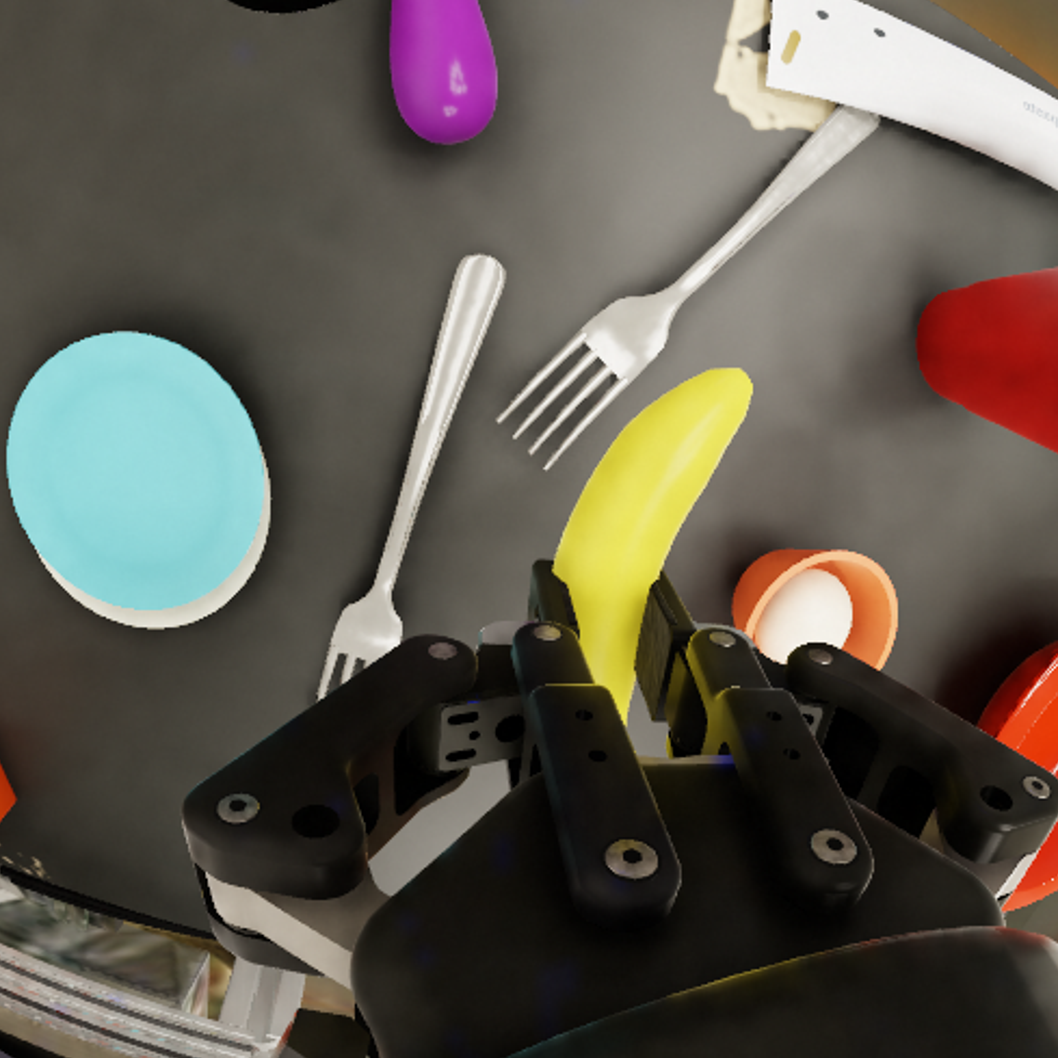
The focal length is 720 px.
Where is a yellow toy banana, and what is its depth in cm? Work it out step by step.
Position in the image: (619, 552)
Edge pixels: (577, 504), (672, 541)
Size in the image = sqrt((672 - 577)^2 + (541 - 504)^2) = 102 px
Real size: about 2.2 cm
Distance from the camera = focal length * real size / size in the image = 720 * 2.2 / 102 = 15.5 cm
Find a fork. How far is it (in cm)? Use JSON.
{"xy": [481, 288], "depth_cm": 22.1}
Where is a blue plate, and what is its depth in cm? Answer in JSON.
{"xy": [91, 433], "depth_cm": 22.5}
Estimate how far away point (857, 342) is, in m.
0.229
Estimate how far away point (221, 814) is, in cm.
8.0
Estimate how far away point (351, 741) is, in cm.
9.6
